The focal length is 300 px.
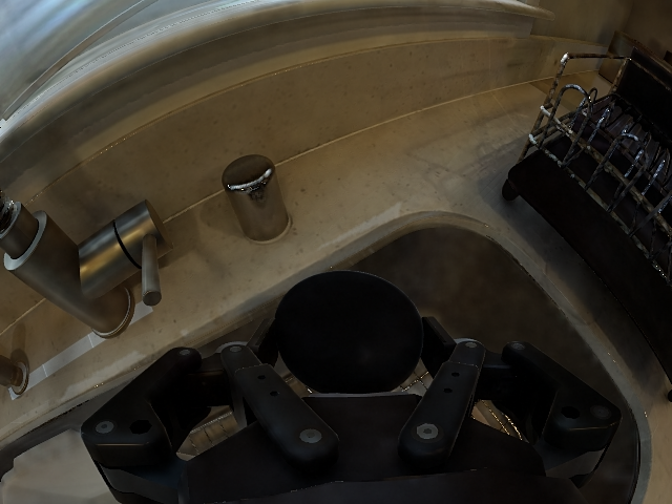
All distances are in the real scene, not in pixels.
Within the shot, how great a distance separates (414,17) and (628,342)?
405mm

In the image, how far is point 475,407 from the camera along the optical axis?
1.265 feet

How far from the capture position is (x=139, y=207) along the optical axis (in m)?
0.181

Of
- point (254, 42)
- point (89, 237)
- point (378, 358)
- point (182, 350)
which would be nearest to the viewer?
point (182, 350)

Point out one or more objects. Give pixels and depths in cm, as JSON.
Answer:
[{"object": "tap lever", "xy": [138, 240], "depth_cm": 17.6}, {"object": "metal tap", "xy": [60, 270], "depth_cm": 14.0}, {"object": "metallic soap pump", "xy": [18, 377], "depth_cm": 16.3}]

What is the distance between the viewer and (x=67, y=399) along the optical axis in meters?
0.170

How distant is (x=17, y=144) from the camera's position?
11.3 centimetres

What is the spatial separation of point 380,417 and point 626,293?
236 mm

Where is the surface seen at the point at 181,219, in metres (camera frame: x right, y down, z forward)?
(-0.153, -0.032, 0.272)

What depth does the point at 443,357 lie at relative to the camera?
110 mm

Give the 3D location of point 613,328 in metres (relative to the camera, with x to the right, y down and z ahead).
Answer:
(0.273, 0.075, 0.203)

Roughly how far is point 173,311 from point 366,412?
206 mm

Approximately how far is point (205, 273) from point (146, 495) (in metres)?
0.208

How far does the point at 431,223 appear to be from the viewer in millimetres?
278

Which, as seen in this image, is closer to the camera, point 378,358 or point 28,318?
point 378,358

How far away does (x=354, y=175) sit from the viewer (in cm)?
30.0

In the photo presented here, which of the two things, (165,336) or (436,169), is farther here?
(436,169)

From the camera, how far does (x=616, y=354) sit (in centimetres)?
18.8
